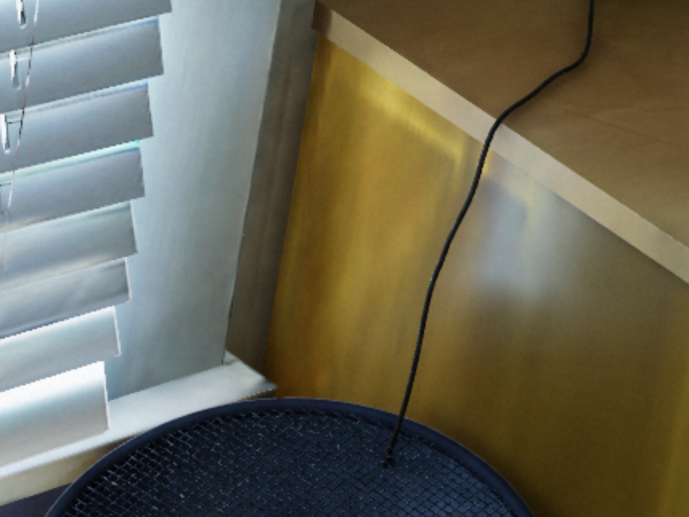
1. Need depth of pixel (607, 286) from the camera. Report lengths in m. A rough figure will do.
2.4
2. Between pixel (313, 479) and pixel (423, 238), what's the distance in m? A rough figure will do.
0.2
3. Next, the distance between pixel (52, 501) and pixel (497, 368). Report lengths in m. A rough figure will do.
0.3
